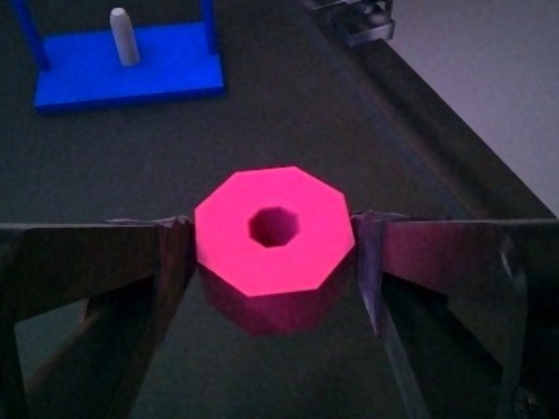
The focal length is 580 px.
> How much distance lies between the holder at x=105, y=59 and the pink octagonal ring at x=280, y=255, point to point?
I'd say 6.5in.
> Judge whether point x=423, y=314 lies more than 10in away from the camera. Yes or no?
No.
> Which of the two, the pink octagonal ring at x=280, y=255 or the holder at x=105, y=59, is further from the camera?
Looks like the holder.
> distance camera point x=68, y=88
The camera is 9.4in from point x=68, y=88.
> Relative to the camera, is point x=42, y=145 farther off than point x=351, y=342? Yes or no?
Yes.
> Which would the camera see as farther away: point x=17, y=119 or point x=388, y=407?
Point x=17, y=119 is further.
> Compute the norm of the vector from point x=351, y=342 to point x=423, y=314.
Around 2.8in, point to point.
